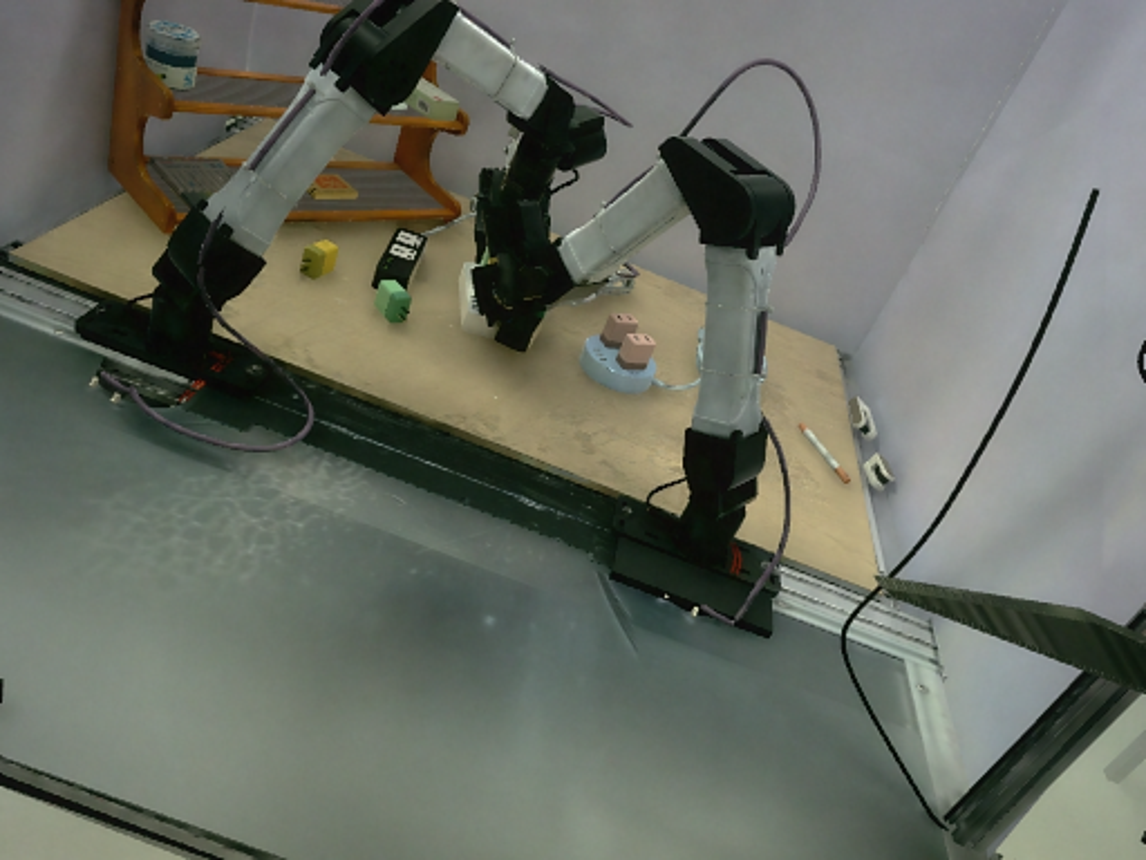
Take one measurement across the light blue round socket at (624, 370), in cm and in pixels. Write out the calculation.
Physical size ≈ 12.3 cm
Opposite edges: (582, 351), (660, 387)
Apparent size = √((660 − 582)² + (387 − 351)²) = 86 px
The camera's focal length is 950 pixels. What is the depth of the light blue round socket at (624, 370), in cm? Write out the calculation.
Depth = focal length × physical size / apparent size = 950 × 12.3 / 86 = 135.9 cm
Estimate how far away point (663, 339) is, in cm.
151.6
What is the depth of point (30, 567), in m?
0.75
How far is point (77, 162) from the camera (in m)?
1.26
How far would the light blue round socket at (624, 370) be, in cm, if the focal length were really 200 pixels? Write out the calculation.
Depth = focal length × physical size / apparent size = 200 × 12.3 / 86 = 28.6 cm
